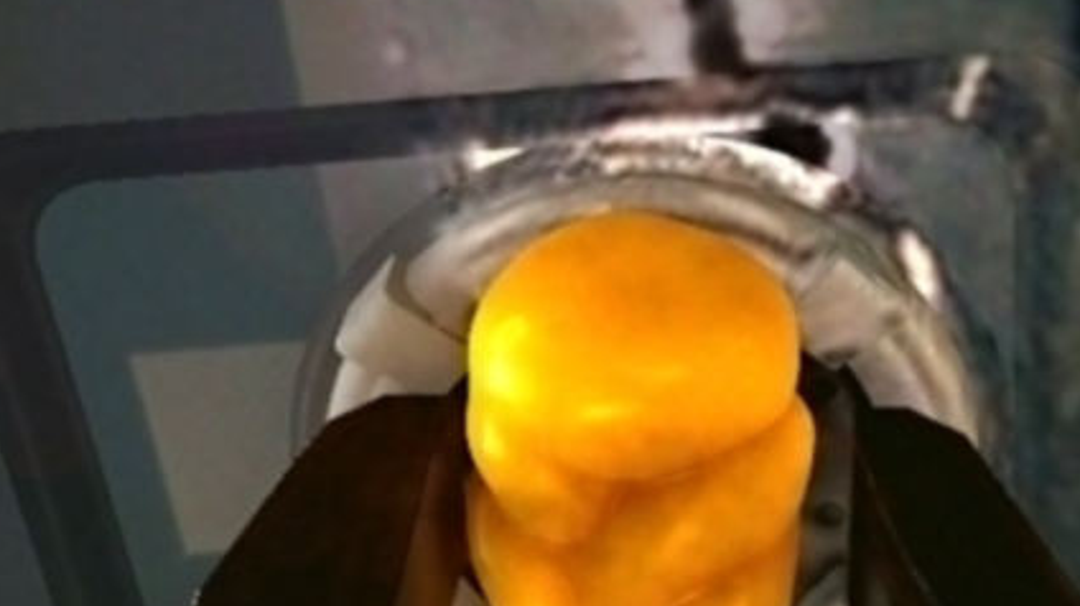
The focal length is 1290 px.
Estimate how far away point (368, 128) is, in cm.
14.7
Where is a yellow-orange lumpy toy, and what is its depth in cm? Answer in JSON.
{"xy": [635, 390], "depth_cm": 12.3}
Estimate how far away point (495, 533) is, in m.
0.142
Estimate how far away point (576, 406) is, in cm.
12.3
